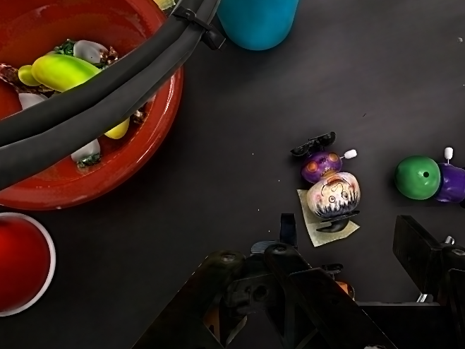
**Question:** gripper to the red cup at x=9, y=276 move?? left right up down fwd back
(Unit: mm) Return JSON. Use signs: + is left and up and forward.
**Answer:** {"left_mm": 214, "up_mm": -51, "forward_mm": 36}

